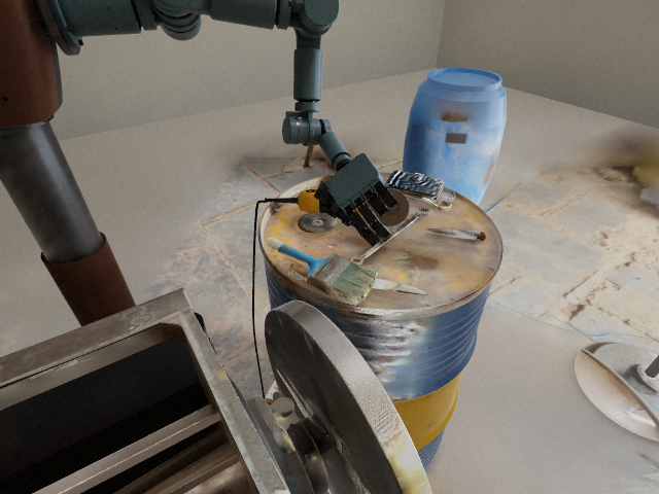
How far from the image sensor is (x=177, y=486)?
1.621ft

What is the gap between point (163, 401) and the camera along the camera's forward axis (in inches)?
28.44

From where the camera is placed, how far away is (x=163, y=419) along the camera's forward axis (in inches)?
29.11

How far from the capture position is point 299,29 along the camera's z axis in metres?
0.824

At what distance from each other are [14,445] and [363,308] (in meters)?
0.607

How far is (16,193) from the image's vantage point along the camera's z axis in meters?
0.865

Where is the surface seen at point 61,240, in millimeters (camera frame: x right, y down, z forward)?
(-659, -16, 950)

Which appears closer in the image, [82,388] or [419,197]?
[82,388]

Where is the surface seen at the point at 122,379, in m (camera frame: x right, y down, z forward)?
(-0.348, 0.222, 0.647)

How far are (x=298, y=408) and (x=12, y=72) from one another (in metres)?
0.831

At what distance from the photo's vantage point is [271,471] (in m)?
0.422

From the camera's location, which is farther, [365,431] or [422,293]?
[422,293]

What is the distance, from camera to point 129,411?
0.691 m

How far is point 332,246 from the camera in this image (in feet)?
3.123

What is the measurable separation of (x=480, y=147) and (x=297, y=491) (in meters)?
2.076

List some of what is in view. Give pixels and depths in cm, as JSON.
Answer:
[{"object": "blue paint brush", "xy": [356, 281], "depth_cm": 80.7}, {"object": "thin ring spanner", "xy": [393, 235], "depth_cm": 98.4}]

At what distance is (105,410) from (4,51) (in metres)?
0.659

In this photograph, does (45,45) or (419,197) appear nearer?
(45,45)
